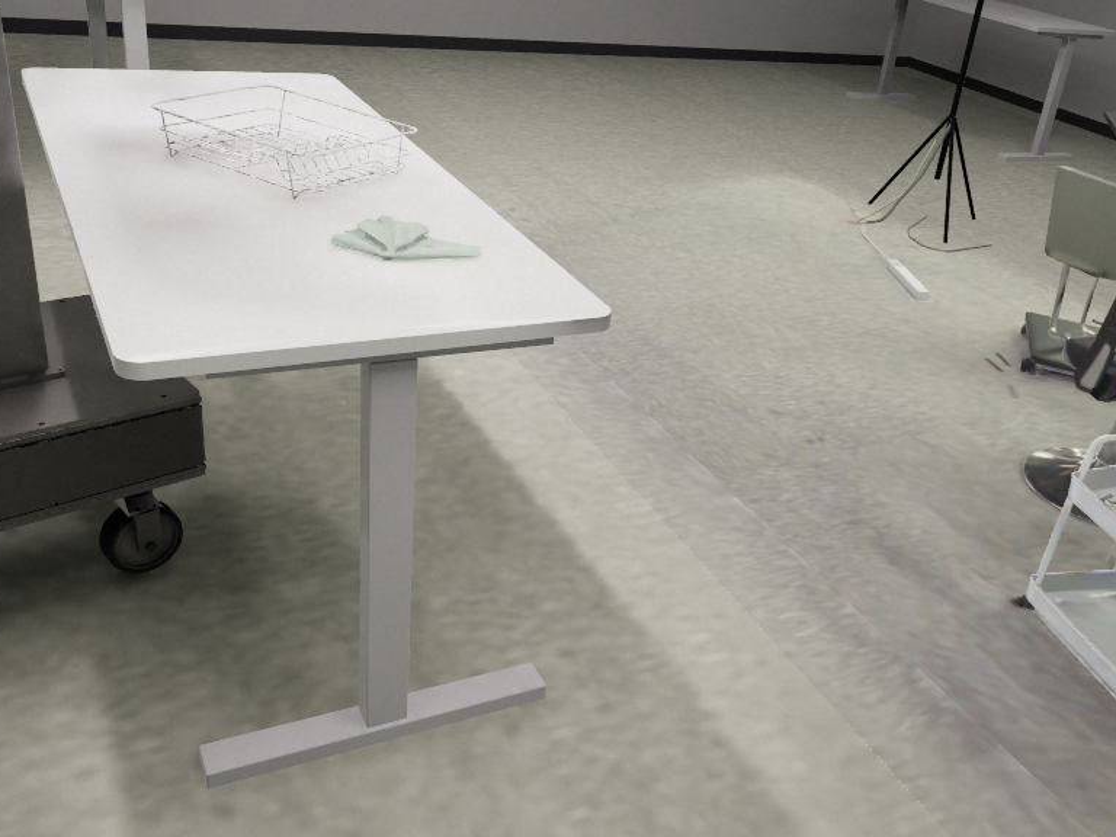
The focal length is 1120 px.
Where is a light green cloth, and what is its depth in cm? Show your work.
Location: (375, 236)
Endpoints: (354, 229), (471, 257)
Size in the image = √((471 - 354)² + (257 - 229)²) = 120 px
Real size ≈ 21.2 cm
Depth = focal length × real size / size in the image = 1120 × 21.2 / 120 = 197.9 cm
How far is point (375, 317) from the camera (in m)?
1.59
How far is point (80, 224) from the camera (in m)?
1.75
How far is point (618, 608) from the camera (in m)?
2.31
